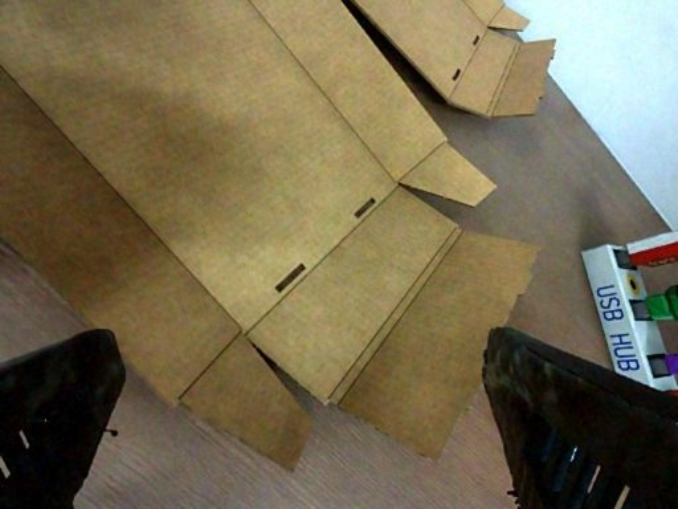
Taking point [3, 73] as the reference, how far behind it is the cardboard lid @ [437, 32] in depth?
roughly 8.7 inches
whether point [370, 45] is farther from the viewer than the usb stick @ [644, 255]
no
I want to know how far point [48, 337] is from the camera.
roughly 6.3 inches
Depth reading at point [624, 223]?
roughly 19.7 inches
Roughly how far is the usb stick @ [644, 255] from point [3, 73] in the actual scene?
roughly 20.1 inches
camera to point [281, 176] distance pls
roughly 9.5 inches
